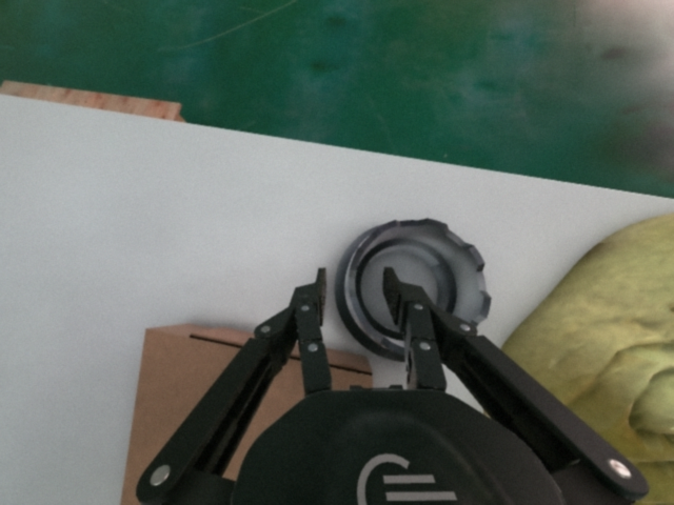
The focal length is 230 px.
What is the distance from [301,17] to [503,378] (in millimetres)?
1741

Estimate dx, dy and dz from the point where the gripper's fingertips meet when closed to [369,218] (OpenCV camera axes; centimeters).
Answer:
(2.0, -5.3, 6.9)

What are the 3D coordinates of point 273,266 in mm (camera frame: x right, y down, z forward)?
(-63, 14, 230)

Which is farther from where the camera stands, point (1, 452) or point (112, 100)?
point (112, 100)

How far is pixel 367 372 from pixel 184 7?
6.570 feet

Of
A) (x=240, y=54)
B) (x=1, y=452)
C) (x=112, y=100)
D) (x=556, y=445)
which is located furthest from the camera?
(x=240, y=54)

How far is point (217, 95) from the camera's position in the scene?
44.79 inches

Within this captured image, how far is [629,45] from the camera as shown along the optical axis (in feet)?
3.636

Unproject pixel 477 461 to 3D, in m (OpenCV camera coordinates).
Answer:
(0.034, 0.051, 0.056)

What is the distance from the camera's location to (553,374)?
0.542ft

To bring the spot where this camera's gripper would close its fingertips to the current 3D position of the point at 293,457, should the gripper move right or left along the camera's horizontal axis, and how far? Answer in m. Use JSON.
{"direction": "left", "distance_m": 0.024}

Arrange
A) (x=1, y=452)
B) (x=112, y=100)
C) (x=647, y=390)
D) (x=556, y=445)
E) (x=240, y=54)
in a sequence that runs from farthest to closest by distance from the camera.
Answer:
1. (x=240, y=54)
2. (x=112, y=100)
3. (x=1, y=452)
4. (x=647, y=390)
5. (x=556, y=445)

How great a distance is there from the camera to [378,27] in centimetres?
119.1

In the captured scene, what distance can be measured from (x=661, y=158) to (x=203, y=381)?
174.4 cm

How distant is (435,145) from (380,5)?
0.873 m

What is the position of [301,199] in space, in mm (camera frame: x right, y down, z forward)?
(-37, -56, 244)

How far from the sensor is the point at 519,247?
0.225 m

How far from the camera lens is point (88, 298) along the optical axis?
23.0 cm

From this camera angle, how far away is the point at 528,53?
1121 mm

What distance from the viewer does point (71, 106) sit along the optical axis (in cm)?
28.2

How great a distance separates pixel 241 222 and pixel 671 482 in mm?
368

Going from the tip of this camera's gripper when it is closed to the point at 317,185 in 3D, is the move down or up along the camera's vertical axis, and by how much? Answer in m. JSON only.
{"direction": "up", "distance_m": 0.089}

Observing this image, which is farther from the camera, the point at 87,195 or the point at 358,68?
the point at 358,68

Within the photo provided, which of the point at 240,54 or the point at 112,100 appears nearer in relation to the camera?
the point at 112,100

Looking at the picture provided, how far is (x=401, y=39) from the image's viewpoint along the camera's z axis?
1169 millimetres

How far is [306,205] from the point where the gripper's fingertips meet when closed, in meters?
0.110

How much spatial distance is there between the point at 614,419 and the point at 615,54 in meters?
1.823
